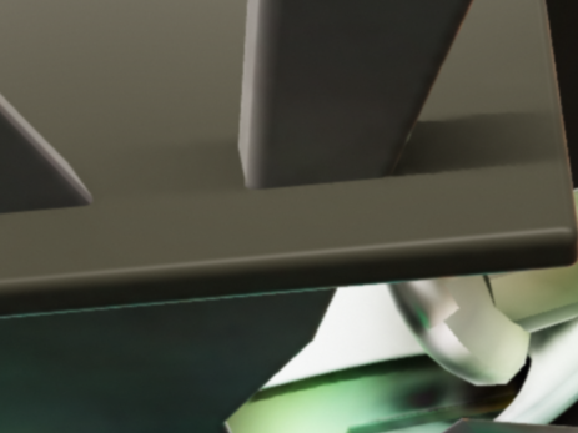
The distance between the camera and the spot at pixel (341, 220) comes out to 9.0 centimeters.
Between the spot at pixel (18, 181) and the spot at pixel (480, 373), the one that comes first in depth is the spot at pixel (18, 181).
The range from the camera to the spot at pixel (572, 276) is 22.2 centimeters.
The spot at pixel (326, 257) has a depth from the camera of 8.8 centimeters.
